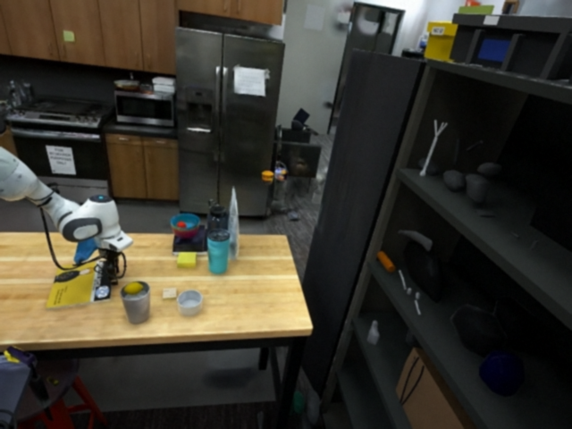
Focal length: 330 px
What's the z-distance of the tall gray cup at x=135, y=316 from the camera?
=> The depth is 107 cm.
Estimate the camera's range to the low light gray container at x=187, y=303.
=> It's about 120 cm away.
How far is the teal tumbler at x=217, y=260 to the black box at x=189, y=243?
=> Straight line: 19 cm.
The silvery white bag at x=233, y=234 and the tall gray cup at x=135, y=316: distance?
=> It's about 48 cm.
